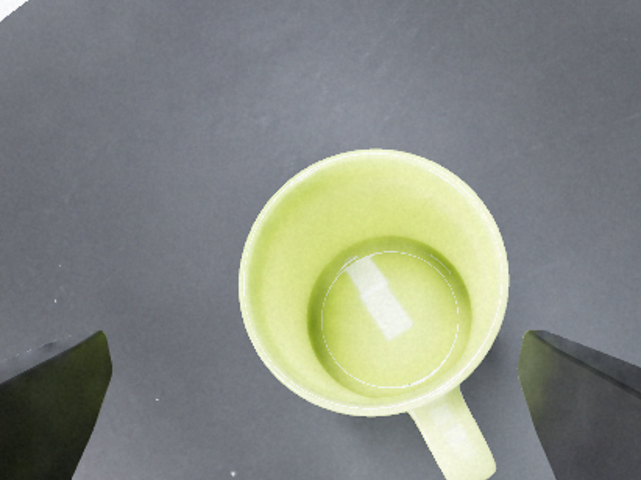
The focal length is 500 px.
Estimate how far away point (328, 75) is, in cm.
27.9
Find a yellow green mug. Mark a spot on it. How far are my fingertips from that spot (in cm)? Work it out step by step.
Where the fingertips would meet: pixel (313, 357), depth ≈ 9.8 cm
Yellow green mug: pixel (364, 242), depth ≈ 23.8 cm
Ahead = object depth - fingertip depth = 23.8 - 9.8 = 14.0 cm
Right of the fingertips ≈ 2.2 cm
Down from the fingertips ≈ -4.0 cm
Straight-line distance = √(ahead² + right² + down²) = √(14.0² + 2.2² + (-4.0)²) = 14.7 cm
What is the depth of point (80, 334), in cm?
9.0
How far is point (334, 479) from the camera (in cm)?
23.3
